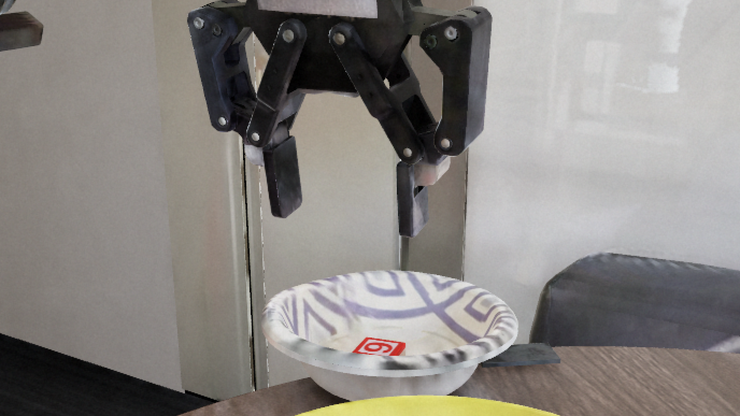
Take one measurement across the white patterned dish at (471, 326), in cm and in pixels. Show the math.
Real size ≈ 14.0 cm
Edges: (268, 341), (518, 326)
Size in the image = √((518 − 268)² + (341 − 326)²) = 250 px
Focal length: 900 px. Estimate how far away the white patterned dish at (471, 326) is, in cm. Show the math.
Distance from the camera = focal length × real size / size in the image = 900 × 14.0 / 250 = 50.4 cm
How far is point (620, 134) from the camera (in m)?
1.80
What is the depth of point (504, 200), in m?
1.97
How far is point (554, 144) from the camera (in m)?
1.88
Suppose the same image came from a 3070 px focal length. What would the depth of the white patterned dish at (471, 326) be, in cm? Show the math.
Distance from the camera = focal length × real size / size in the image = 3070 × 14.0 / 250 = 171.9 cm
